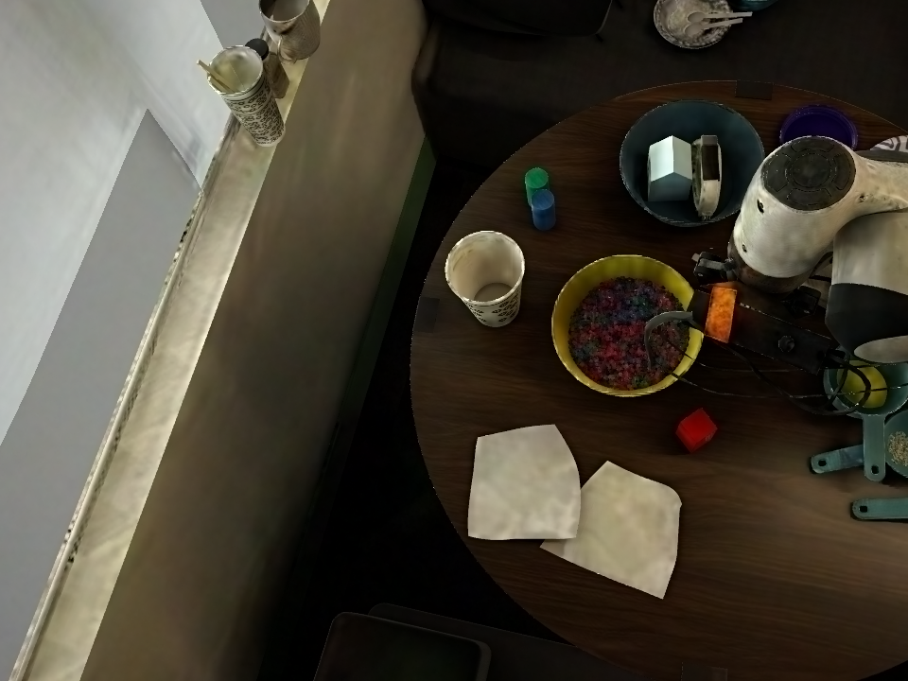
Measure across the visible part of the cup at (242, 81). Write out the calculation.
Physical size ≈ 17.2 cm
Edges: (219, 52), (285, 133)
Size in pixels = √((285 − 219)² + (133 − 52)²) = 104 px
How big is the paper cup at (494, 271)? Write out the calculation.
Physical size ≈ 8.8 cm
Edges: (463, 300), (520, 249)
Size in pixels = √((520 − 463)² + (300 − 249)²) = 76 px
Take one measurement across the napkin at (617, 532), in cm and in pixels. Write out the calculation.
Physical size ≈ 12.2 cm
Edges: (600, 574), (642, 476)
Size in pixels = √((642 − 600)² + (574 − 476)²) = 107 px
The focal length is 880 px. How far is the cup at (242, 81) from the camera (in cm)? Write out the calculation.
Distance from the camera = focal length × physical size / size in pixels = 880 × 17.2 / 104 = 145.5 cm
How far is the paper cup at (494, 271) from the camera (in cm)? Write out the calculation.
Distance from the camera = focal length × physical size / size in pixels = 880 × 8.8 / 76 = 101.9 cm
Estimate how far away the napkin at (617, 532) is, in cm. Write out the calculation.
Distance from the camera = focal length × physical size / size in pixels = 880 × 12.2 / 107 = 100.3 cm
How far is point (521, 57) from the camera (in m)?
2.02
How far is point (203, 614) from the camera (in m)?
1.56
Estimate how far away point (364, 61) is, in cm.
177.8
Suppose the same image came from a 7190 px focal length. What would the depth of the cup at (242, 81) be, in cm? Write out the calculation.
Distance from the camera = focal length × physical size / size in pixels = 7190 × 17.2 / 104 = 1189.1 cm
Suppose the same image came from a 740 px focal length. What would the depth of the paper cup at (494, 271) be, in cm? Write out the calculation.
Distance from the camera = focal length × physical size / size in pixels = 740 × 8.8 / 76 = 85.7 cm
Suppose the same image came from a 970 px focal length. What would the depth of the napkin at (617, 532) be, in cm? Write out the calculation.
Distance from the camera = focal length × physical size / size in pixels = 970 × 12.2 / 107 = 110.6 cm
